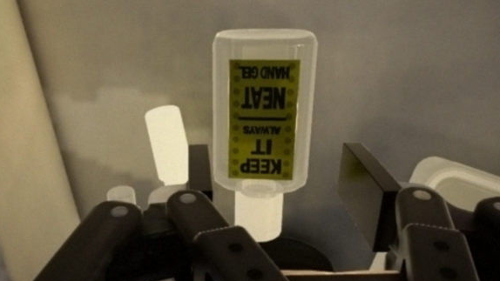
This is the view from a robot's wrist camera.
distance, fingertips to the clear bottle located at (x=268, y=133) (centimeters): 2
the point at (x=371, y=254) separation from fingertips (centimeters): 11
